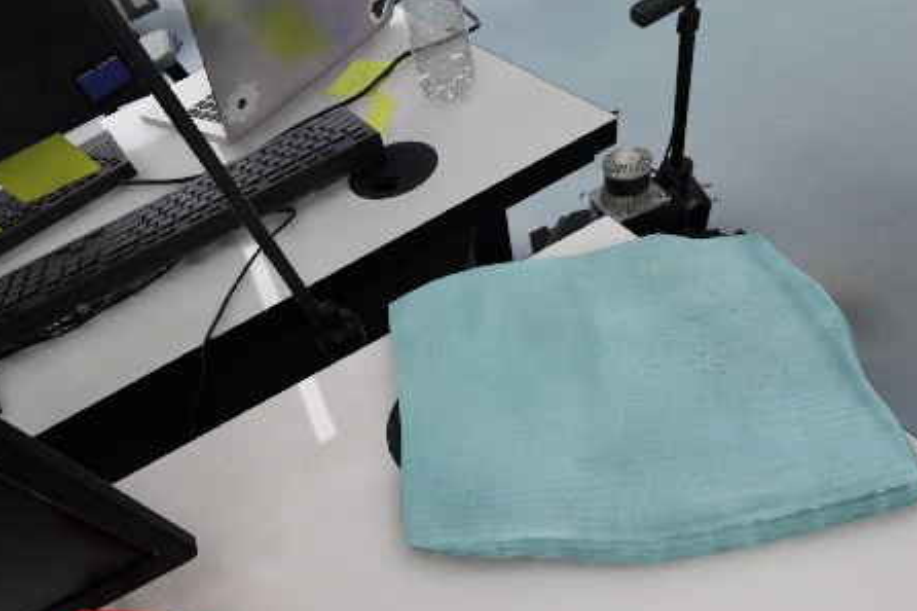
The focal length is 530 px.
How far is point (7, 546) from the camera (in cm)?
22.1
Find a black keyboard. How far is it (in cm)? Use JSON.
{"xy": [116, 266], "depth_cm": 48.2}
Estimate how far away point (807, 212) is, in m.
1.349
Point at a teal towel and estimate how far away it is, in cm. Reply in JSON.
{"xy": [663, 338], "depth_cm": 31.0}
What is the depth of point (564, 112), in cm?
50.0
